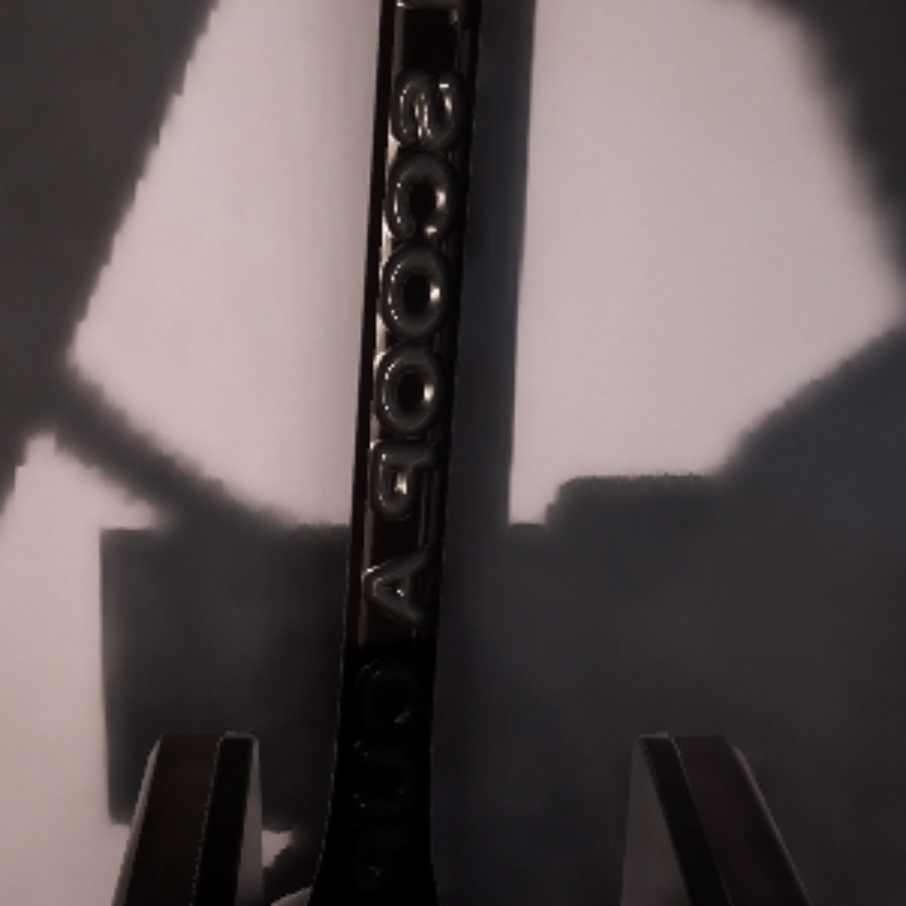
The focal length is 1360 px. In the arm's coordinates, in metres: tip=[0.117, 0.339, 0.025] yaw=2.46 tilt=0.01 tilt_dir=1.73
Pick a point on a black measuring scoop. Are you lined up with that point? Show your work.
Black measuring scoop: at (404, 272)
Where the gripper would land: (427, 677)
Error right in the image ≈ -0.002 m
Error up in the image ≈ 0.039 m
Image right, in the arm's axes = (cos(yaw), sin(yaw)) = (cos(2.46), sin(2.46)) = (-0.777, 0.630)
Image up, in the arm's axes = (-sin(yaw), cos(yaw)) = (-0.630, -0.777)
Move = error right · image right + error up · image up = -0.002 · (-0.777, 0.630) + 0.039 · (-0.630, -0.777) = (-0.023, -0.032) m
New position = tip + move = (0.117, 0.339) + (-0.023, -0.032) = (0.094, 0.307) m
Distance to move = √((-0.023)² + (-0.032)²) = 0.039 m
Lined up (within 0.02 m)? 0.039 ≥ 0.02, so no
